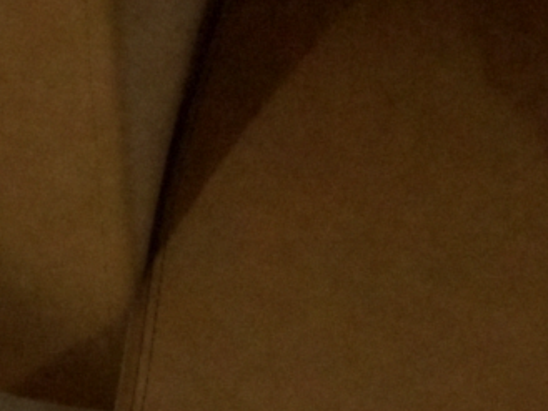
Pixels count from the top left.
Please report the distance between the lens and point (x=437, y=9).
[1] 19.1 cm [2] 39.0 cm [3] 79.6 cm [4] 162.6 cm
[3]
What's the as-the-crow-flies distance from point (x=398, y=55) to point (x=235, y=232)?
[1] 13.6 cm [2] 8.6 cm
[1]
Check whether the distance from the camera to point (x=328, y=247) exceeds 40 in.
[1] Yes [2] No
[2]
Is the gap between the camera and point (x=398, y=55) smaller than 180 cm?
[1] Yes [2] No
[1]
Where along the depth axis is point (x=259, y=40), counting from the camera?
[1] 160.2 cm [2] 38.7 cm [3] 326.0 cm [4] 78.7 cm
[4]
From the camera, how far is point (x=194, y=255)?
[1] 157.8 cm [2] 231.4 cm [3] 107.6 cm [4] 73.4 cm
[4]
